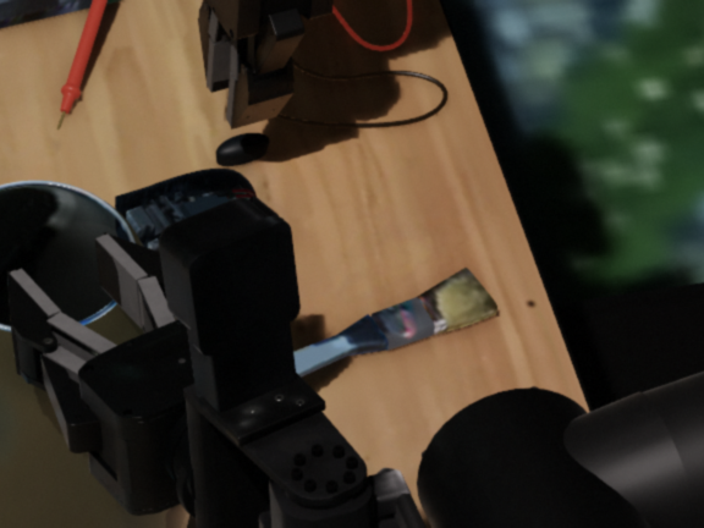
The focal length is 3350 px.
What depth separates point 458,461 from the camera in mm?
1331

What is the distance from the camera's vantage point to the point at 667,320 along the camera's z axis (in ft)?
7.63

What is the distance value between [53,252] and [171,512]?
0.447ft

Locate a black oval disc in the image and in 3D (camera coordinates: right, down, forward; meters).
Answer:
[234, 150], at (-0.063, -0.061, 1.797)

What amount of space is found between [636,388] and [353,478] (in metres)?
1.02

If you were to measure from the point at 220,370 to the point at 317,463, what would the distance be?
0.05 m

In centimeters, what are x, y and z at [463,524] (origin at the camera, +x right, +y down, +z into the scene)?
(4.4, 10.2, 131.5)

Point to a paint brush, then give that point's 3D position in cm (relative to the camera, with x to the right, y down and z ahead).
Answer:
[433,309], at (4.2, 2.4, 173.6)

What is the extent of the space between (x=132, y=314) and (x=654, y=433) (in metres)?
0.26

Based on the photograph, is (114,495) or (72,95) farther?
(72,95)

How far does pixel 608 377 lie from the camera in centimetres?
228.8

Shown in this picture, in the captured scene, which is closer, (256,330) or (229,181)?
(256,330)

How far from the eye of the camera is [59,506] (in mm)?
1520

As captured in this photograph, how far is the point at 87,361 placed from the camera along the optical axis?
141.6 centimetres

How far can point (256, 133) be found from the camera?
5.922 feet

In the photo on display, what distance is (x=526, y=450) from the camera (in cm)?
131.8

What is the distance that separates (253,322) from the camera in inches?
51.15

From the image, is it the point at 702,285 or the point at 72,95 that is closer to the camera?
the point at 72,95

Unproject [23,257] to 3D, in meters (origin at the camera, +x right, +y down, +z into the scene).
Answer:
(-0.157, -0.003, 1.596)
